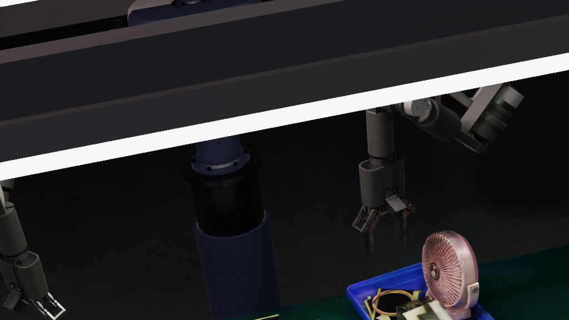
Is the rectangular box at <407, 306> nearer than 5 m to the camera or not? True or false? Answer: true
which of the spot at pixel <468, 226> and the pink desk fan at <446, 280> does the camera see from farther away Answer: the spot at pixel <468, 226>
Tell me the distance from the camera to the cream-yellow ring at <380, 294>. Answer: 2.24 m
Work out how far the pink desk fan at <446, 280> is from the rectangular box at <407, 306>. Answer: 0.09 m
